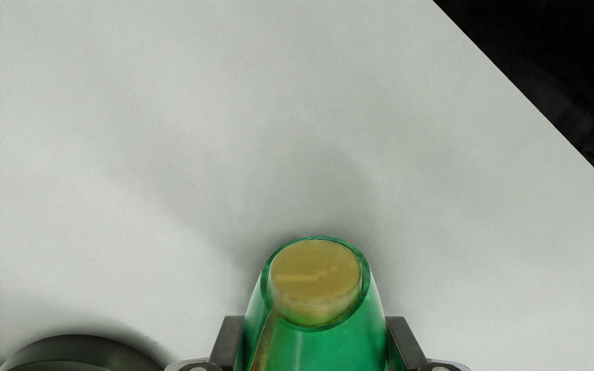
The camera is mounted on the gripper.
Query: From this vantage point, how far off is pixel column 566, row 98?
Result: around 931 millimeters
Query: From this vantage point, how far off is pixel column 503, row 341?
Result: around 191 millimeters
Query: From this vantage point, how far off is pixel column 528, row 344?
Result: around 192 millimeters
